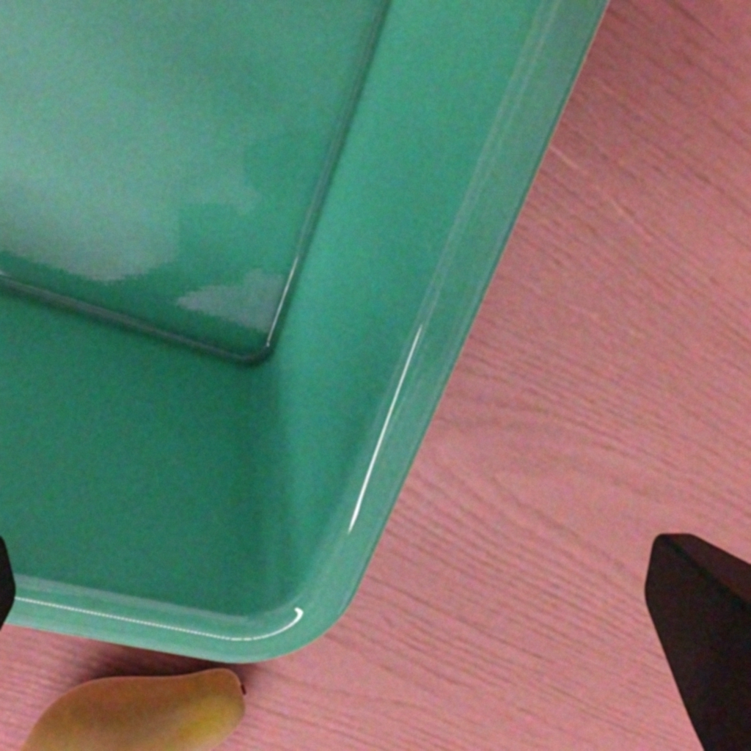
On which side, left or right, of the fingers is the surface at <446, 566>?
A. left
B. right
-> B
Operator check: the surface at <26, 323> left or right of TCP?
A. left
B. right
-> A
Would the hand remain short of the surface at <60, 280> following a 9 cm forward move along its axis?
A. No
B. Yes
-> B
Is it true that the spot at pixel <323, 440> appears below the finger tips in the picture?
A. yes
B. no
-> B
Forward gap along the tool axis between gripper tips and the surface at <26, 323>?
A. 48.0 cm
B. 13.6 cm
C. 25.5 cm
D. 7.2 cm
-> B
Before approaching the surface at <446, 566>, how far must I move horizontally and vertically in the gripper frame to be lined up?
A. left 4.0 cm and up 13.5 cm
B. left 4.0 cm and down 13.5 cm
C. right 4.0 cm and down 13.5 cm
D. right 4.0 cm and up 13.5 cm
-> C
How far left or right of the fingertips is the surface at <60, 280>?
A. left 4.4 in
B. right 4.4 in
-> A
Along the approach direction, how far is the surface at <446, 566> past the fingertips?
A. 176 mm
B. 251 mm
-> A
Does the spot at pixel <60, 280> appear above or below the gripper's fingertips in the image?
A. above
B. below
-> A
